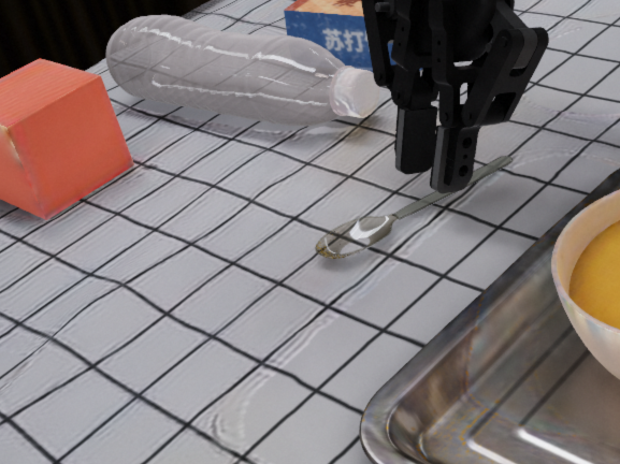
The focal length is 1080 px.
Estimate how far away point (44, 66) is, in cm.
71.3
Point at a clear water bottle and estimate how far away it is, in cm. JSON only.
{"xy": [134, 49], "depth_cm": 75.4}
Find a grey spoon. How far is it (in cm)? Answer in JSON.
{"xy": [372, 230], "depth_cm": 60.0}
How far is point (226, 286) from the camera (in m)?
0.58
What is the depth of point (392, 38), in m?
0.61
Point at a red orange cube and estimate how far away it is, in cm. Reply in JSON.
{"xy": [61, 134], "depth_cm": 67.1}
